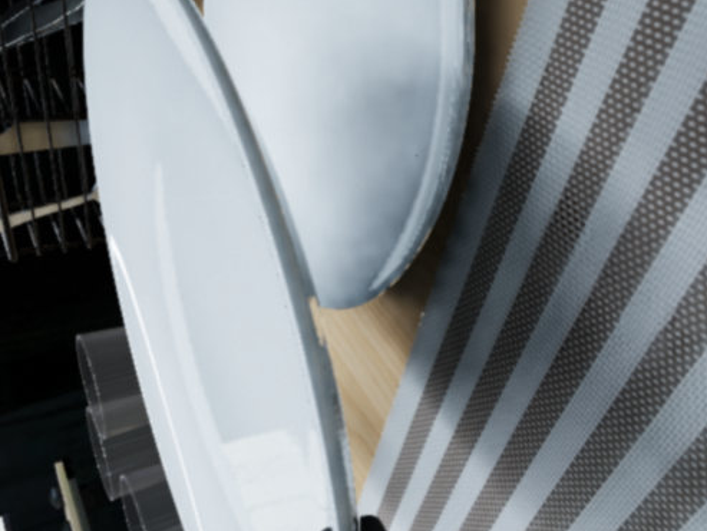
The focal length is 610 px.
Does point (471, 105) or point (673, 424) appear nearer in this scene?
point (673, 424)

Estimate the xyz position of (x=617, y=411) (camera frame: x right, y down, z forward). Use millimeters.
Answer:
(76, 42, 171)

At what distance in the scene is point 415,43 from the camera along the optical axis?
8.12 inches

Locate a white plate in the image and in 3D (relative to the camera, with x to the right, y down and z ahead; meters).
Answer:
[179, 238], at (-0.054, -0.008, 0.188)

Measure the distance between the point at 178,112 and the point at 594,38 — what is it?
0.11 meters

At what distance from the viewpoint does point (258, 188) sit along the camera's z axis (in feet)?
0.27

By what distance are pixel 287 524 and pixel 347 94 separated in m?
0.17

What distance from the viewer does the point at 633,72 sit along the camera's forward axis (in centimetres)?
15.3

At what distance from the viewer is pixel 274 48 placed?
29.1 centimetres

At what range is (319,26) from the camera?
0.836 ft

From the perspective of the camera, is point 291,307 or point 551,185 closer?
point 291,307

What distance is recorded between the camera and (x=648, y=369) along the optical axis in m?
0.16

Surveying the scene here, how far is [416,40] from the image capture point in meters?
0.20

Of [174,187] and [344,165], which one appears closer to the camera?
[174,187]

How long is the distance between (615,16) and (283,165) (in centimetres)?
18.0

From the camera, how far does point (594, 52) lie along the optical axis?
162 mm

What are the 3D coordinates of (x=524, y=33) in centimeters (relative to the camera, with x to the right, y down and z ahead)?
(4.9, -6.6, 18.0)

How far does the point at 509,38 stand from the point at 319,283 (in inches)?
5.21
